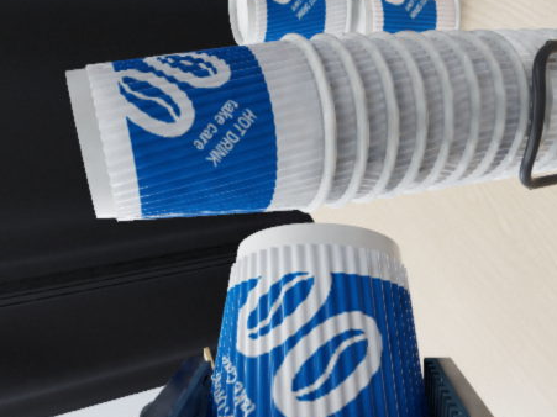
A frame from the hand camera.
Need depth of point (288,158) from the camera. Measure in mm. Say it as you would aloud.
one hundred ninety-seven millimetres

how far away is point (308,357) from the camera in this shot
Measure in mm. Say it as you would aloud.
one hundred twenty-five millimetres

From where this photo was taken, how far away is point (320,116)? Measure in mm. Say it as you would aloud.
one hundred ninety-seven millimetres

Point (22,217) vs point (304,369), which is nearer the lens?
point (304,369)

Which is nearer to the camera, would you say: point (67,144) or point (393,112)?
point (393,112)

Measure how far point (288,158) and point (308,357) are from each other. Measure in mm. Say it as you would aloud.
ninety-three millimetres

